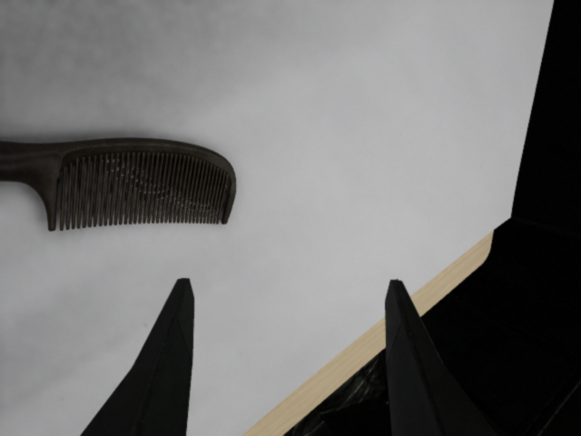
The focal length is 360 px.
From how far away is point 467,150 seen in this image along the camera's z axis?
1.347ft

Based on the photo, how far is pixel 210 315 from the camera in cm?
27.8

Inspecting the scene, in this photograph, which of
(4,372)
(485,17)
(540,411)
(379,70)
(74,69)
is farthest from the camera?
(540,411)

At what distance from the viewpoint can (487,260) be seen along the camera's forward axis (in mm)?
1472

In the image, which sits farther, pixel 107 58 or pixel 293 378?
pixel 293 378

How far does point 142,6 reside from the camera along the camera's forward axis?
178 mm

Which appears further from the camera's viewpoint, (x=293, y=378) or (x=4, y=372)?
(x=293, y=378)

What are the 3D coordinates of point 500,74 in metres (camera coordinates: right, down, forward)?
(0.228, -0.156, 0.391)

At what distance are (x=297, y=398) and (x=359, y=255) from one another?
0.664 feet

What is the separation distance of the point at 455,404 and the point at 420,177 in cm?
32.5

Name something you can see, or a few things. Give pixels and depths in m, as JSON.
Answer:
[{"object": "dark comb", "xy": [173, 162], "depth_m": 0.209}]

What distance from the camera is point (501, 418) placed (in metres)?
1.260

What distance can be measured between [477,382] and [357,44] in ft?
4.925

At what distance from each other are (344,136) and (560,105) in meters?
1.178

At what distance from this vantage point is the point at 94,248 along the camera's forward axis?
0.208 metres

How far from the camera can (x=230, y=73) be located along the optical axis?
8.53 inches

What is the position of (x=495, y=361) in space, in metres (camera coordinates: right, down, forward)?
(0.814, 0.568, 1.432)

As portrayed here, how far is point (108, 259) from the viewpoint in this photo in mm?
215
